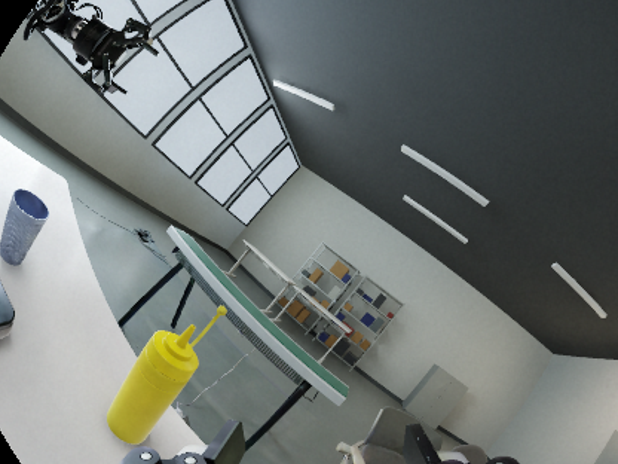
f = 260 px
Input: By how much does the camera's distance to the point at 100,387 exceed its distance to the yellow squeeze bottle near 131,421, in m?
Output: 0.045
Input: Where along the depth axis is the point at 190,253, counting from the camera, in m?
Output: 1.555
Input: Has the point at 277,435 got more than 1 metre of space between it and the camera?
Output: yes
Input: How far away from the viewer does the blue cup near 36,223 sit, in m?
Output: 0.258
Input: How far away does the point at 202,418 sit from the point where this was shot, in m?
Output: 1.176
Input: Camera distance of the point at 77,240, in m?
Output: 0.491
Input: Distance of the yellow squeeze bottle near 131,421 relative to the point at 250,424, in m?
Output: 1.624
